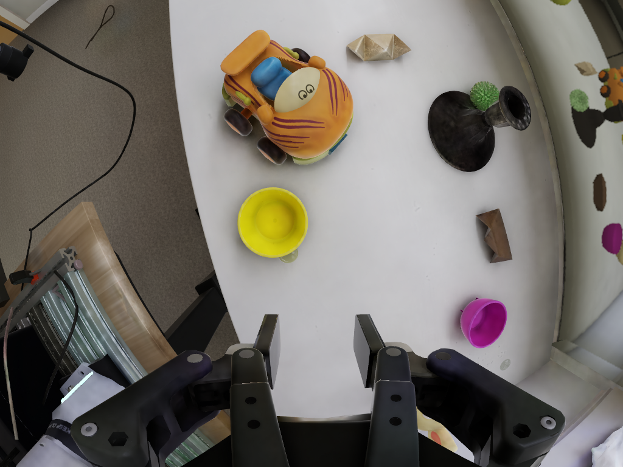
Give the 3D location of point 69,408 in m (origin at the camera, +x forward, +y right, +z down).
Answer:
(0.201, -0.321, 0.232)

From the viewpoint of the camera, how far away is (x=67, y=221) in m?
0.308

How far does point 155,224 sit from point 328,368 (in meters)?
1.100

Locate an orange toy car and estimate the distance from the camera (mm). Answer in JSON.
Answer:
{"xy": [268, 92], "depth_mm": 200}

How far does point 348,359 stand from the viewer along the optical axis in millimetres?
277

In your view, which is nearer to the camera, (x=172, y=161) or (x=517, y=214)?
(x=517, y=214)

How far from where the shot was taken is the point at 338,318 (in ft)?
0.887

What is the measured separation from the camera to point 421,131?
255 mm

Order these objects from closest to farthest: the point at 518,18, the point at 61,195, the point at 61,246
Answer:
1. the point at 518,18
2. the point at 61,246
3. the point at 61,195

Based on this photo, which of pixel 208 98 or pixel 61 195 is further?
pixel 61 195

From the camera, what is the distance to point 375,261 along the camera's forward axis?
266mm

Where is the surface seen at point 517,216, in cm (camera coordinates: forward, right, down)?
(27.3, 25.9, -2.2)

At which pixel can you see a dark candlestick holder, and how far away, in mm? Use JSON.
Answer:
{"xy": [458, 131], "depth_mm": 239}

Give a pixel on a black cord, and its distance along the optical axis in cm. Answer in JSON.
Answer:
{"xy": [56, 273], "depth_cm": 25.8}

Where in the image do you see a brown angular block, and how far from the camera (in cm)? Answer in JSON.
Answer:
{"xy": [493, 240], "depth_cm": 25.2}

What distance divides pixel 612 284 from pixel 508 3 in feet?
1.333

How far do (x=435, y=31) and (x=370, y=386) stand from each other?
36.4 cm

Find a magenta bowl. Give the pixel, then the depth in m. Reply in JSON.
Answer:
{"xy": [488, 326], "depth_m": 0.273}

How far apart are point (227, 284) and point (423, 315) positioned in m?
0.214

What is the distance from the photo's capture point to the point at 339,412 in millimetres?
285

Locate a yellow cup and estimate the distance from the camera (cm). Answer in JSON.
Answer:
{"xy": [263, 215], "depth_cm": 25.2}

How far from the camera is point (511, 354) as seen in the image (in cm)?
29.6

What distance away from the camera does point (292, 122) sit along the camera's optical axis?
0.190 m
